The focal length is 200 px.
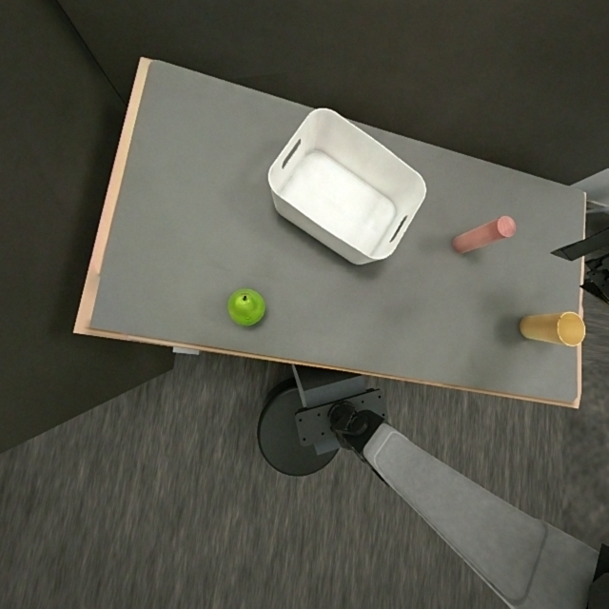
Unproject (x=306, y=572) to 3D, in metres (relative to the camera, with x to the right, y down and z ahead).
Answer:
(0.014, 1.553, 1.142)

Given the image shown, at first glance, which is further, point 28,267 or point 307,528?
point 307,528

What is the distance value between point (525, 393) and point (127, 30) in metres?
1.243

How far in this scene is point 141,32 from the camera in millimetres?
417

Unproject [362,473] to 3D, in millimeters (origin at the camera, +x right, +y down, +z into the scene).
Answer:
(357, 1046, 1221)

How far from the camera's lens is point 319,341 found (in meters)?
0.441

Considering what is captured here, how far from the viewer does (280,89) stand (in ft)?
1.571

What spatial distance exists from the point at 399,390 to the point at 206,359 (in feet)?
3.995

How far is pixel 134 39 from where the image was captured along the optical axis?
0.429 m

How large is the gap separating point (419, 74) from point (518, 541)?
0.707 meters

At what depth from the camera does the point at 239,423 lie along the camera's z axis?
3.756ft

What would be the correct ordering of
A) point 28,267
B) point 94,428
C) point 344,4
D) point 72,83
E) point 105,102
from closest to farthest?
point 344,4 < point 28,267 < point 72,83 < point 105,102 < point 94,428

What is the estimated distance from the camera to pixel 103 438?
1.051m

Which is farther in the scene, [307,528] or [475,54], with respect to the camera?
[307,528]

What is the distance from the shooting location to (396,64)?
1.316 ft

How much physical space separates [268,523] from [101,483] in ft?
3.033

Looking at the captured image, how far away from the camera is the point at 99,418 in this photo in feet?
3.458
